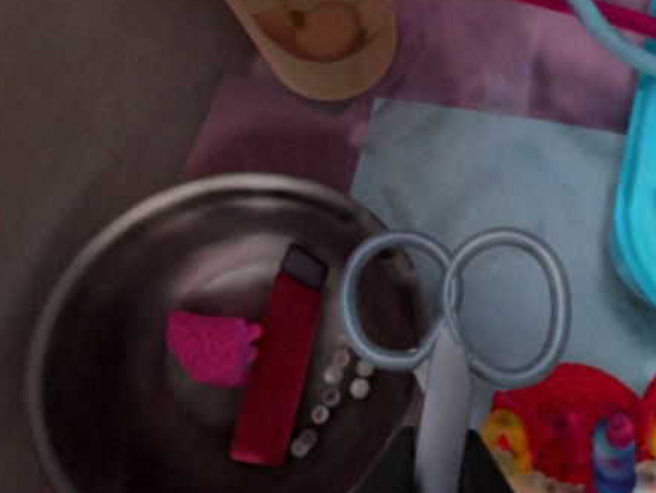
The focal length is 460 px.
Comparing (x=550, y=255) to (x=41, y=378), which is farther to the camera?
(x=41, y=378)

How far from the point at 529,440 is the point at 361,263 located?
0.343 feet

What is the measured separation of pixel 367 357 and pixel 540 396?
0.115 meters

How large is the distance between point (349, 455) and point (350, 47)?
6.77 inches

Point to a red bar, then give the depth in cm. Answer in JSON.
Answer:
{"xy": [261, 437], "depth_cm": 20.6}

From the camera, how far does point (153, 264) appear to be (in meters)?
0.215

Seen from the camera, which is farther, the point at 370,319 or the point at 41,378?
the point at 370,319

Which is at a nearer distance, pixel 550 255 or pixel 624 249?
pixel 550 255

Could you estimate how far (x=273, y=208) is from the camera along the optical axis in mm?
206

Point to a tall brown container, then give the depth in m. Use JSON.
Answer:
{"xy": [323, 40], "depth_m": 0.190}

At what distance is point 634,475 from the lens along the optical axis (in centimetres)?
14.0

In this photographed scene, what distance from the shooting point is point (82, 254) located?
195 millimetres

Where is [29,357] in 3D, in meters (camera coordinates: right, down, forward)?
(-0.101, 0.038, 0.190)

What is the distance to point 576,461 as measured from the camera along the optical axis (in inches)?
6.04

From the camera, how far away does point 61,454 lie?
186 mm

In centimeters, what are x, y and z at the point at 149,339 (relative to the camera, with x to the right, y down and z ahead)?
(-7.4, 3.9, 22.3)

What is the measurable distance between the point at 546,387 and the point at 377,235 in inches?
4.92

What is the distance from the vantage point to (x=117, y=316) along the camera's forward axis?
213mm

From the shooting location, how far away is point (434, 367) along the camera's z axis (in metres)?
0.092
